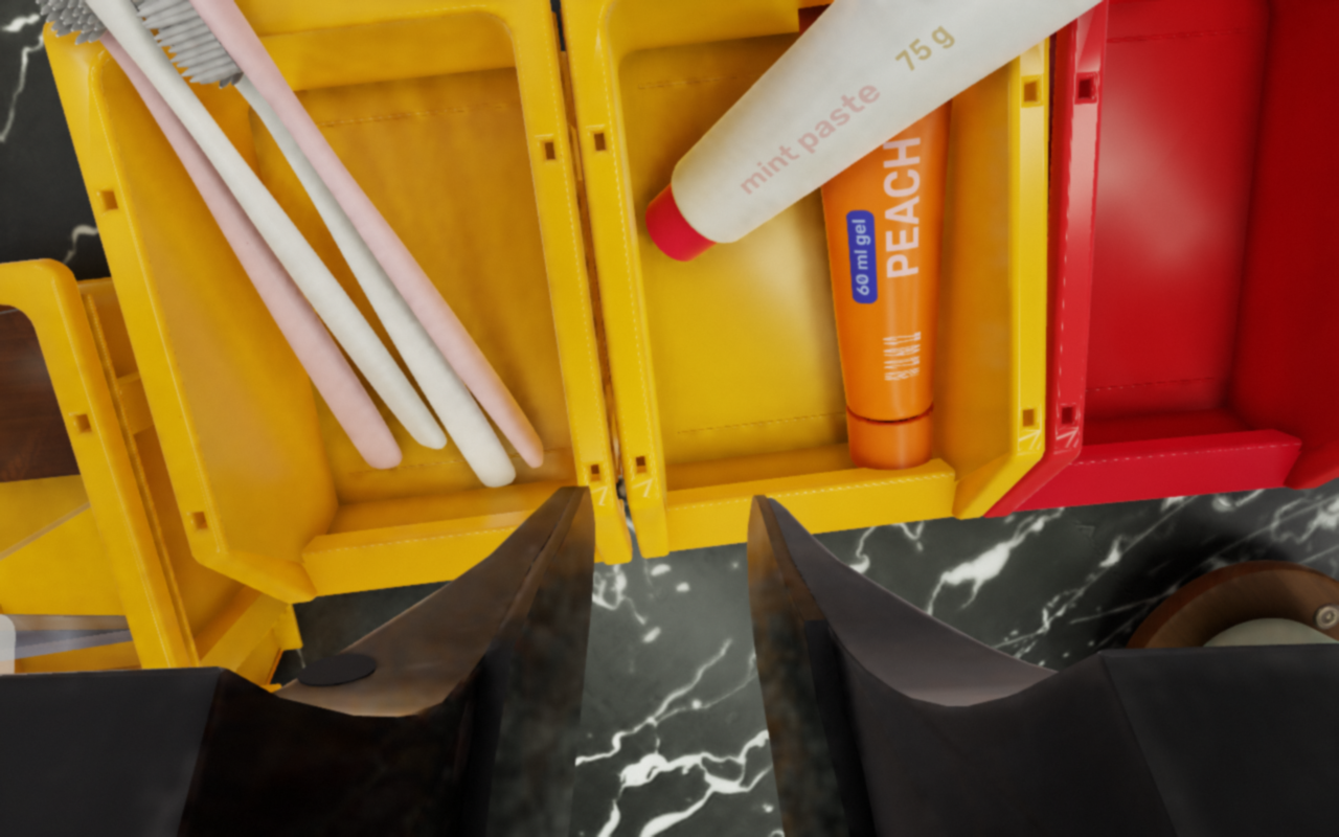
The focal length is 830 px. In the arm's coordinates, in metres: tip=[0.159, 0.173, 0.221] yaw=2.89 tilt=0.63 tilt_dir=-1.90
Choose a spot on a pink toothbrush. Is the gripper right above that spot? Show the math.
Pink toothbrush: pixel (218, 26)
Going straight down, the gripper lands at: (651, 325)
Error right in the image ≈ -0.088 m
Error up in the image ≈ 0.083 m
Image right, in the arm's axes = (cos(yaw), sin(yaw)) = (cos(2.89), sin(2.89)) = (-0.969, 0.249)
Image up, in the arm's axes = (-sin(yaw), cos(yaw)) = (-0.249, -0.969)
Move = error right × image right + error up × image up = -0.088 × (-0.969, 0.249) + 0.083 × (-0.249, -0.969) = (0.065, -0.102) m
New position = tip + move = (0.159, 0.173) + (0.065, -0.102) = (0.224, 0.071) m
Distance to move = √(0.065² + (-0.102)²) = 0.121 m
Lined up (within 0.02 m)? 0.121 ≥ 0.02, so no
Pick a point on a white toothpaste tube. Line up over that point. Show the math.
White toothpaste tube: pixel (901, 73)
Going straight down, the gripper lands at: (651, 325)
Error right in the image ≈ 0.060 m
Error up in the image ≈ 0.071 m
Image right, in the arm's axes = (cos(yaw), sin(yaw)) = (cos(2.89), sin(2.89)) = (-0.969, 0.249)
Image up, in the arm's axes = (-sin(yaw), cos(yaw)) = (-0.249, -0.969)
Move = error right × image right + error up × image up = 0.060 × (-0.969, 0.249) + 0.071 × (-0.249, -0.969) = (-0.076, -0.054) m
New position = tip + move = (0.159, 0.173) + (-0.076, -0.054) = (0.083, 0.119) m
Distance to move = √((-0.076)² + (-0.054)²) = 0.093 m
Lined up before the move (within 0.02 m)? 0.093 ≥ 0.02, so no
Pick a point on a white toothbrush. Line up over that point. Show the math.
White toothbrush: pixel (423, 426)
Going straight down, the gripper lands at: (651, 325)
Error right in the image ≈ -0.080 m
Error up in the image ≈ -0.030 m
Image right, in the arm's axes = (cos(yaw), sin(yaw)) = (cos(2.89), sin(2.89)) = (-0.969, 0.249)
Image up, in the arm's axes = (-sin(yaw), cos(yaw)) = (-0.249, -0.969)
Move = error right × image right + error up × image up = -0.080 × (-0.969, 0.249) + (-0.030) × (-0.249, -0.969) = (0.085, 0.009) m
New position = tip + move = (0.159, 0.173) + (0.085, 0.009) = (0.244, 0.182) m
Distance to move = √(0.085² + 0.009²) = 0.085 m
Lined up before the move (within 0.02 m)? 0.085 ≥ 0.02, so no
